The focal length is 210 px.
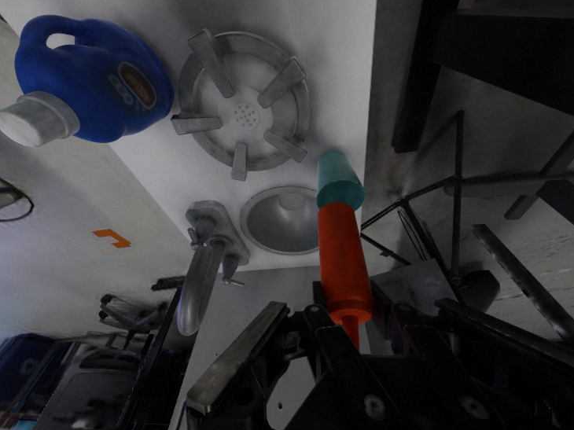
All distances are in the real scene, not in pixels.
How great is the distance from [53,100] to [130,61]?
0.06 m

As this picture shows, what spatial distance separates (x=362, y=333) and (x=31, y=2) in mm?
506

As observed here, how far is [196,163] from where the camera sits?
26.9 centimetres

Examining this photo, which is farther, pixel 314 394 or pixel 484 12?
pixel 484 12

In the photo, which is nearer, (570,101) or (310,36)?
(310,36)

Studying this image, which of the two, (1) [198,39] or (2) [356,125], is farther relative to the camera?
(2) [356,125]

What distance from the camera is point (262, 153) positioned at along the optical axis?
253mm

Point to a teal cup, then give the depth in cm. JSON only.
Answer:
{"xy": [351, 190], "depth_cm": 23.8}

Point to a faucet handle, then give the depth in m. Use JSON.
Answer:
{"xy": [199, 239], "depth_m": 0.292}

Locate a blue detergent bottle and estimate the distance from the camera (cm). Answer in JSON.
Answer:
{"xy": [127, 71], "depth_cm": 15.1}

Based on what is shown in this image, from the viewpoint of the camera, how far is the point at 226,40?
17.1 cm

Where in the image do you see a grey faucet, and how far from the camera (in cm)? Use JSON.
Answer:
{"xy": [194, 314], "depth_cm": 21.6}

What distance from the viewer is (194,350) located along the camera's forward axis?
1.189 ft

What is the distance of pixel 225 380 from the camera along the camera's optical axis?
68 millimetres

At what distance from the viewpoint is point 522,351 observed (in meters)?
0.08

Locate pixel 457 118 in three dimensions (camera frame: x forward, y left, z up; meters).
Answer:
(0.622, -0.508, 0.288)

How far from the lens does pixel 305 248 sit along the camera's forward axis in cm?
39.2

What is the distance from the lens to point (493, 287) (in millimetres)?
1065

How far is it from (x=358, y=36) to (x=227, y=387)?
24.3 cm

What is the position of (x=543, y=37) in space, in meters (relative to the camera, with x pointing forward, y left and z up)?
(0.244, -0.303, 0.209)

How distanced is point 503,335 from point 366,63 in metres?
0.21

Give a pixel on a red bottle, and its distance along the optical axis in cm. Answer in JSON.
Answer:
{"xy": [340, 265], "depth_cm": 14.4}
